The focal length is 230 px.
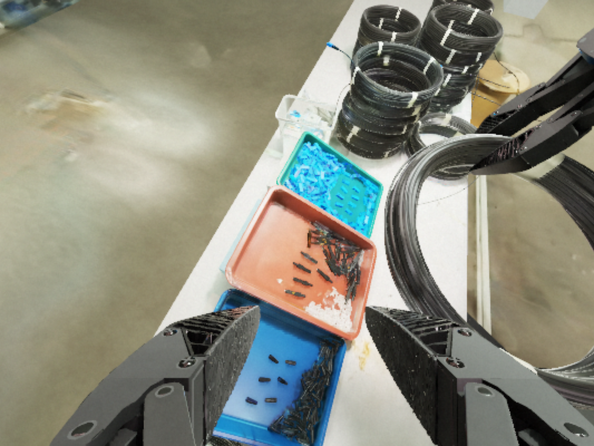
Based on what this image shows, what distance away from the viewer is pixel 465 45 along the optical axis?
29.15 inches

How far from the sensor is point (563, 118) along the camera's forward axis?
0.208 meters

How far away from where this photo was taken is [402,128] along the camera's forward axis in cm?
72.0

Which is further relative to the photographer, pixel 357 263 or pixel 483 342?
pixel 357 263

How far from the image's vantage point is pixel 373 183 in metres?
0.754

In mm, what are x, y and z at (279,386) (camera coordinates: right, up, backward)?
(-34, -345, -483)

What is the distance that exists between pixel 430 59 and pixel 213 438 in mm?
1098

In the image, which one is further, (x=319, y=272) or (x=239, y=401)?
(x=319, y=272)

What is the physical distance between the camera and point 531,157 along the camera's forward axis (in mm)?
229

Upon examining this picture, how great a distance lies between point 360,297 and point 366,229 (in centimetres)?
20.4

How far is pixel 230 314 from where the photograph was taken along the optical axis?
0.111m

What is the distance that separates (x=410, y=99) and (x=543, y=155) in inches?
18.69

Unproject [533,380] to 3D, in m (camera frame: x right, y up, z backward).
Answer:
(0.063, -0.042, -0.058)

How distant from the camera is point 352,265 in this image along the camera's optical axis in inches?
24.90

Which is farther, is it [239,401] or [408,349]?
[239,401]

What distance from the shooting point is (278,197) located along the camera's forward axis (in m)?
0.604

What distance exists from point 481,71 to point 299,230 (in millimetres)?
1710

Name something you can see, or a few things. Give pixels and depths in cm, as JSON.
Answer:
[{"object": "red tray", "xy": [273, 226], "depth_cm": 58.7}, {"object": "ring", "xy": [494, 27], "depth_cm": 79.6}, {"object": "green tray", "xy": [312, 139], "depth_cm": 70.2}, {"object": "clear plastic box", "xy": [324, 117], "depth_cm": 76.2}, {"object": "blue tray", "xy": [247, 427], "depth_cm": 43.1}]
